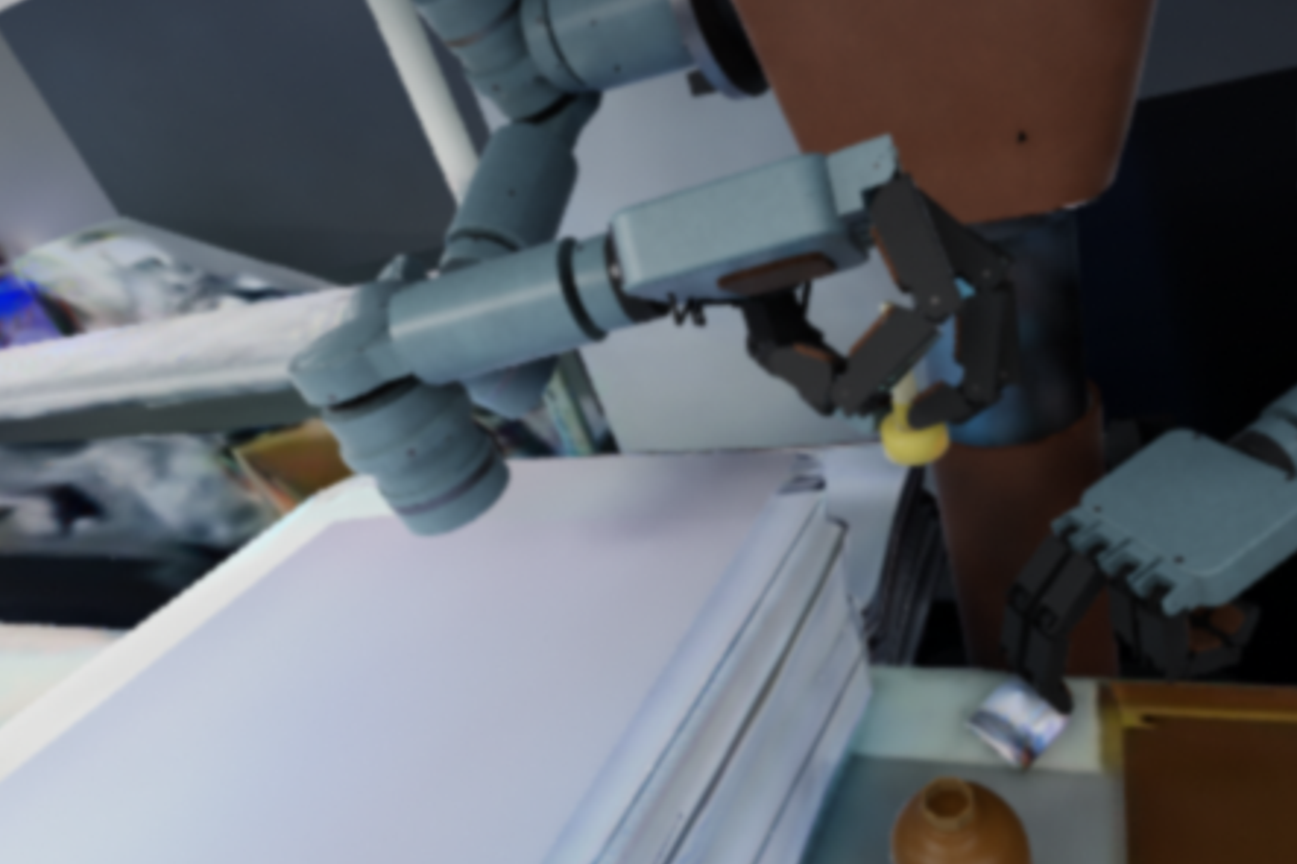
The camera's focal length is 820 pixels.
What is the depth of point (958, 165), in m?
0.551
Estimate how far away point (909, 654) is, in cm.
81.8
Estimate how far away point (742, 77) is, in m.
0.638
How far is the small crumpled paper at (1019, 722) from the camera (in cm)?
53.6
